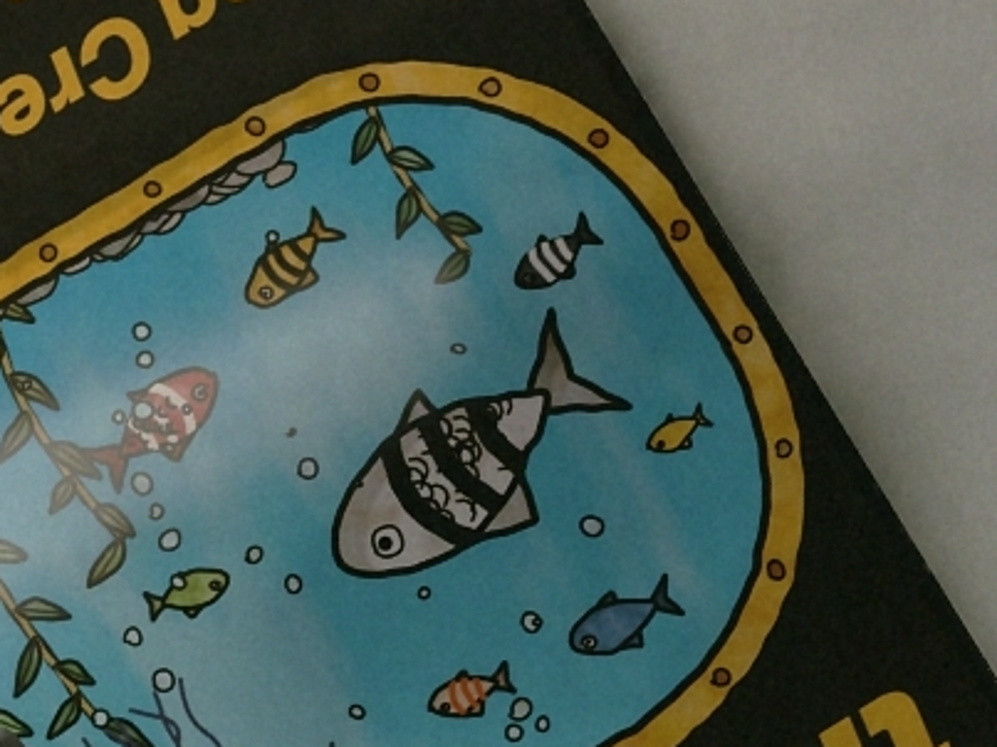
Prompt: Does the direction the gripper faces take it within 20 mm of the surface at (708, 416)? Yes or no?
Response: no

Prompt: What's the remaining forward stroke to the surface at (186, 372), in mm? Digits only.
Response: 64

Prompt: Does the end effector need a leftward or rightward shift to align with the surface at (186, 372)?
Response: left

